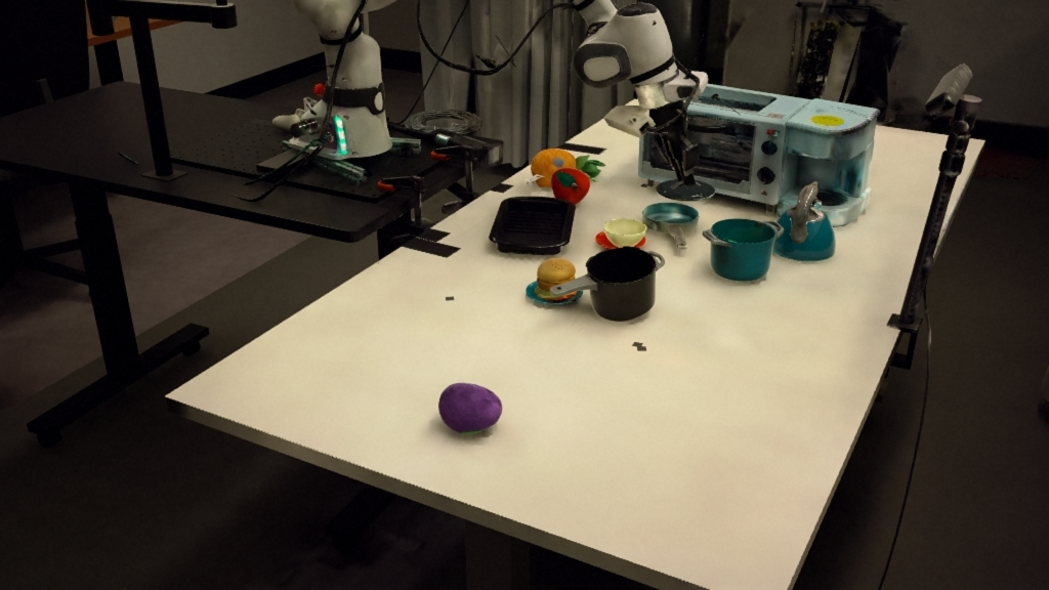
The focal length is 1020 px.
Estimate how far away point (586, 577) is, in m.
2.25
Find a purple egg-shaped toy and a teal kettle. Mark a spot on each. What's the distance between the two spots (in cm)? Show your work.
Purple egg-shaped toy: pixel (456, 398), depth ≈ 138.9 cm
Teal kettle: pixel (800, 245), depth ≈ 189.9 cm
Difference in the image plane ≈ 64.9 cm
Depth difference = 189.9 - 138.9 = 51.0 cm
Distance = √(difference in the image plane² + depth difference²) = √(64.9² + 51.0²) = 82.5 cm
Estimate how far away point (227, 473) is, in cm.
258.9
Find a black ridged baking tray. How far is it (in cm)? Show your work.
Position in the image: (527, 233)
Opposite edges: (493, 222), (571, 228)
Size in pixels = √((571 - 493)² + (228 - 222)²) = 78 px
Actual size ≈ 15.2 cm
Distance = focal length × actual size / size in pixels = 1020 × 15.2 / 78 = 198.8 cm
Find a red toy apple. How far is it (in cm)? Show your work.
Position in the image: (574, 180)
Opposite edges: (551, 178), (588, 191)
Size in pixels = √((588 - 551)² + (191 - 178)²) = 39 px
Actual size ≈ 8.3 cm
Distance = focal length × actual size / size in pixels = 1020 × 8.3 / 39 = 217.1 cm
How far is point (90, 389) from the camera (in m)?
2.79
